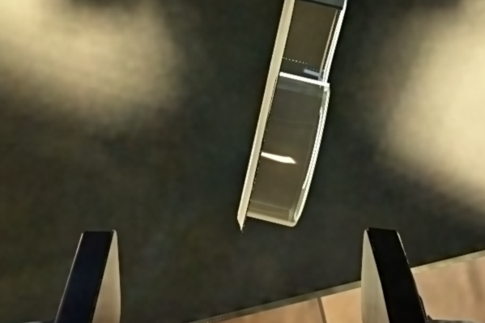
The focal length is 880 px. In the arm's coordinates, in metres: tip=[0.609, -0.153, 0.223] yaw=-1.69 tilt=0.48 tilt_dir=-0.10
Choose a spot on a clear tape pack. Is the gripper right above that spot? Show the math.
Clear tape pack: at (268, 172)
Where the gripper would land: (245, 211)
Gap right in the image: about 0.008 m
Gap up in the image: about 0.017 m
Image right, in the arm's axes = (cos(yaw), sin(yaw)) = (cos(-1.69), sin(-1.69)) = (-0.119, -0.993)
Image up, in the arm's axes = (-sin(yaw), cos(yaw)) = (0.993, -0.119)
Move = gap right * image right + gap up * image up = 0.008 * (-0.119, -0.993) + 0.017 * (0.993, -0.119) = (0.016, -0.010) m
Target = tip + move = (0.609, -0.153) + (0.016, -0.010) = (0.625, -0.163) m
Distance to move = sqrt(0.016^2 + (-0.010)^2) = 0.019 m
Lined up (within 0.02 m)? 0.019 < 0.02, so yes
